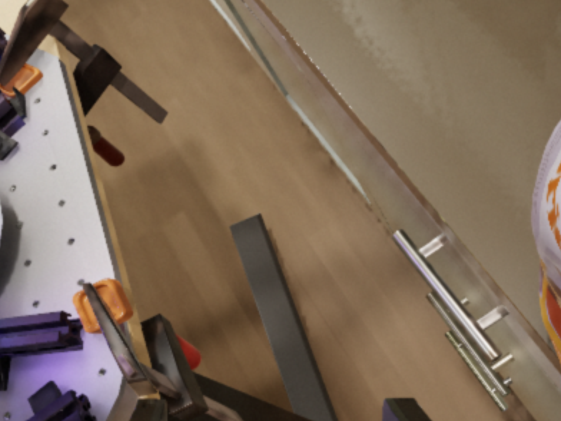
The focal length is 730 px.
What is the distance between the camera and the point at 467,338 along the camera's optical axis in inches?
31.15

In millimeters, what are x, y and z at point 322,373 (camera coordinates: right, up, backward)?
(81, -314, -1407)

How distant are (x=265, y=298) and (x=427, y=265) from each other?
83.2 cm

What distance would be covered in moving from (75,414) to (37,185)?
0.215 m

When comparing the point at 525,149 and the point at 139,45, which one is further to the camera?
the point at 139,45

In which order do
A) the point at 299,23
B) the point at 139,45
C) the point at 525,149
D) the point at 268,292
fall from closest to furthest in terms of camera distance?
the point at 525,149, the point at 299,23, the point at 268,292, the point at 139,45

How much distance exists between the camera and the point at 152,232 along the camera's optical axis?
1.643m

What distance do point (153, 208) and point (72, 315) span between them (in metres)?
1.117

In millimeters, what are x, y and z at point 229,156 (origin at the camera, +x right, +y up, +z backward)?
(-116, 122, -1650)

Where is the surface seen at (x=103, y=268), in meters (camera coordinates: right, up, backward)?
(-0.139, -0.046, -0.567)

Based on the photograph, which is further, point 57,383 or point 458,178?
point 57,383

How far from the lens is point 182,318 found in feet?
5.061

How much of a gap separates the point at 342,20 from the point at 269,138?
1069mm

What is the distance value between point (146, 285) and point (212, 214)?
8.49 inches

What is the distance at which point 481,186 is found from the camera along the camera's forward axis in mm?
485

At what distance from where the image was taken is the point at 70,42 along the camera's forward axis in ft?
2.320

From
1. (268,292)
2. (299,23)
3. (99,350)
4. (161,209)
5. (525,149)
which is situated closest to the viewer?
(525,149)

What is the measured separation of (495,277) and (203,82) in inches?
54.02

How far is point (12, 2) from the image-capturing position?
2.384 ft

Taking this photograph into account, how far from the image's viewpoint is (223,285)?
60.59 inches

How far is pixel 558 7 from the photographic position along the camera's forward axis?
51.3 cm

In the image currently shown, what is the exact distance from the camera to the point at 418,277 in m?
1.415

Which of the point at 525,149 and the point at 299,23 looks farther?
the point at 299,23
